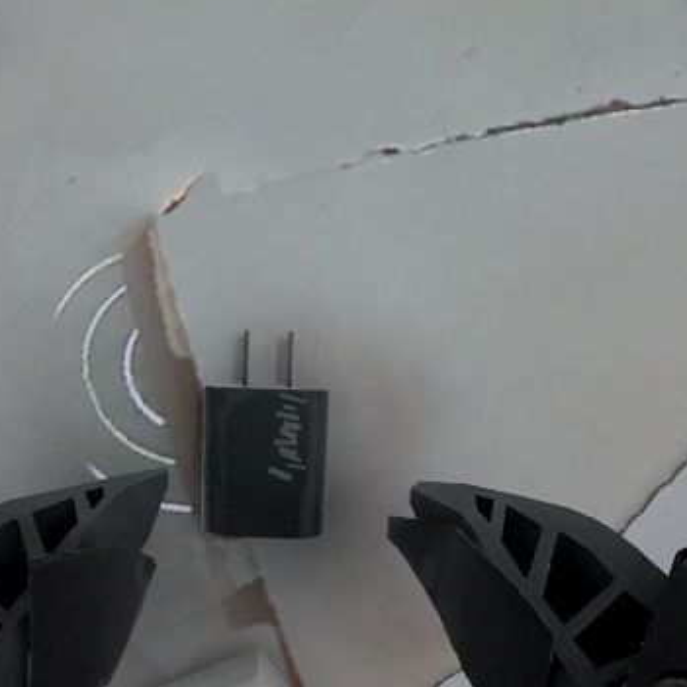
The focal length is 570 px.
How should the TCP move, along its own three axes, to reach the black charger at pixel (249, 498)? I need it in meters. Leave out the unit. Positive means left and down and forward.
(0.010, 0.016, 0.034)

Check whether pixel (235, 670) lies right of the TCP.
No.

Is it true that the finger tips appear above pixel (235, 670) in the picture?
Yes.

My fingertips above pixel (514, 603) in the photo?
Yes.

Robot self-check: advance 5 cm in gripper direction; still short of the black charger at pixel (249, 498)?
No.

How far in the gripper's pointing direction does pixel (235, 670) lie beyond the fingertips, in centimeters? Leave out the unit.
2.7

